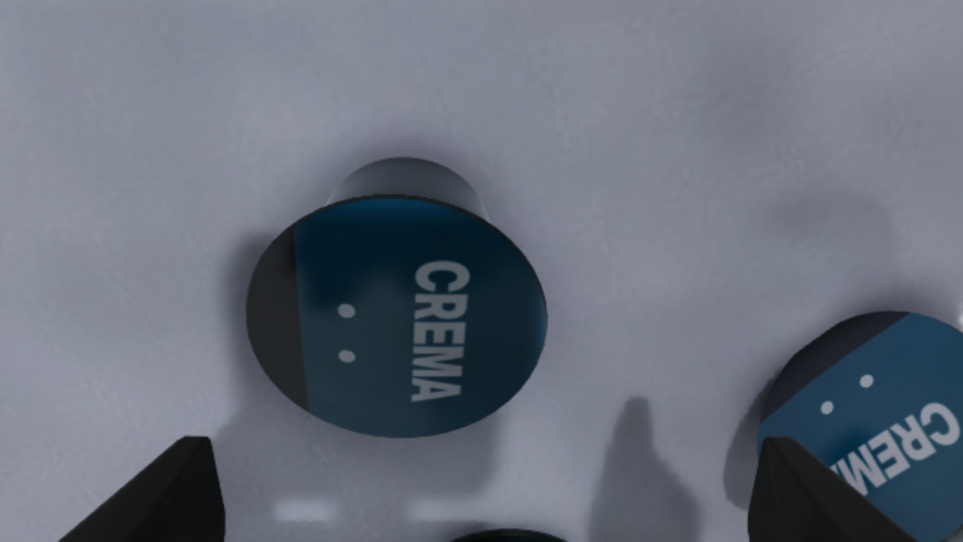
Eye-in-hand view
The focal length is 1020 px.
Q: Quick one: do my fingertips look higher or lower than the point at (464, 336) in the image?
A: lower
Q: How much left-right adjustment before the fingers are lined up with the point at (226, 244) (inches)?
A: left: 1.6in
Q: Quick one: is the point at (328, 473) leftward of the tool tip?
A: yes
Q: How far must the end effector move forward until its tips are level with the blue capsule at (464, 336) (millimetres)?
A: 21mm
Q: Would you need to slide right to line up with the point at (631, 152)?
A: yes
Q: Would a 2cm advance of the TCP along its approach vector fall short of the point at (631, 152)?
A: yes
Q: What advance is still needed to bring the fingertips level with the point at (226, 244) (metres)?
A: 0.049m
